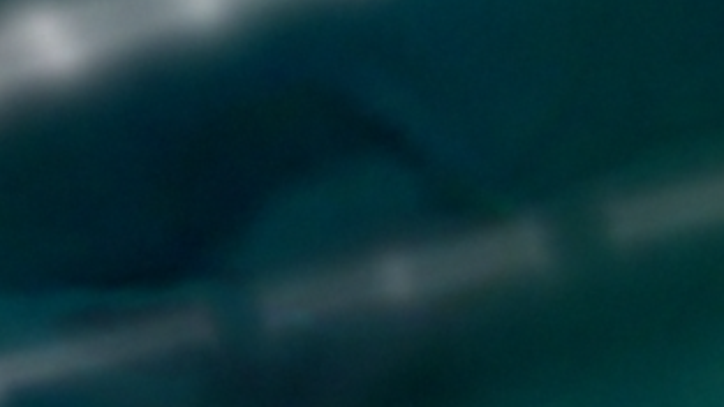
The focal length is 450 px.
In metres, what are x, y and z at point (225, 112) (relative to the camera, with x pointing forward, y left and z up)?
(0.051, 0.016, 0.010)

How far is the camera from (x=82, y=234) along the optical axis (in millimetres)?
55

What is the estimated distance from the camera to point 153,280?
60mm

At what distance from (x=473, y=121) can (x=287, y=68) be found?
21 mm

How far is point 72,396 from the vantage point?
2.70 inches

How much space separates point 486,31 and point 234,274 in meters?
0.042

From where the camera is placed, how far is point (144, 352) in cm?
6.5

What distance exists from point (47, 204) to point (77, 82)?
0.017 m

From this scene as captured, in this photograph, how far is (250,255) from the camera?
0.059 m

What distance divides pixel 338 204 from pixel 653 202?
4.0 cm

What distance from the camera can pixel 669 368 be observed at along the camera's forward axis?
76 mm

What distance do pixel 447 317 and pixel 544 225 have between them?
0.019m

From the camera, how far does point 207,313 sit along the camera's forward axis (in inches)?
2.48

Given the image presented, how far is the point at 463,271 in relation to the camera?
0.208 ft

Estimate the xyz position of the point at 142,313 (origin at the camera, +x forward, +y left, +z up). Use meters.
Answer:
(0.062, 0.033, -0.017)

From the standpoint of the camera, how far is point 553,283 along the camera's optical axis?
0.215 ft

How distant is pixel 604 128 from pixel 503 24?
1.8 centimetres

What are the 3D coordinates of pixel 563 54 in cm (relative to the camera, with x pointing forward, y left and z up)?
(5.1, -2.0, 1.5)
